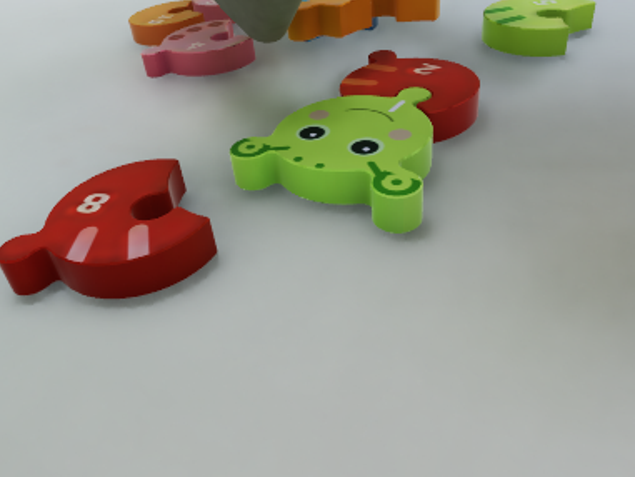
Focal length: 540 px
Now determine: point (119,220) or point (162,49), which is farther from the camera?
point (162,49)

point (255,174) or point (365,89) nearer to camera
point (255,174)

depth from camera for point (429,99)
roughly 18.4 centimeters

